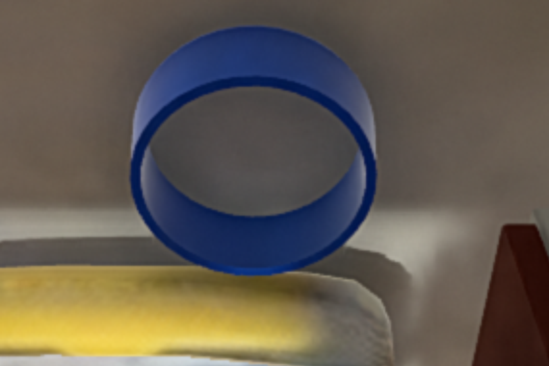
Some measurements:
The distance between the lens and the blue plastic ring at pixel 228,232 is 0.136 m.
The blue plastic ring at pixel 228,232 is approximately 0.031 m in width.
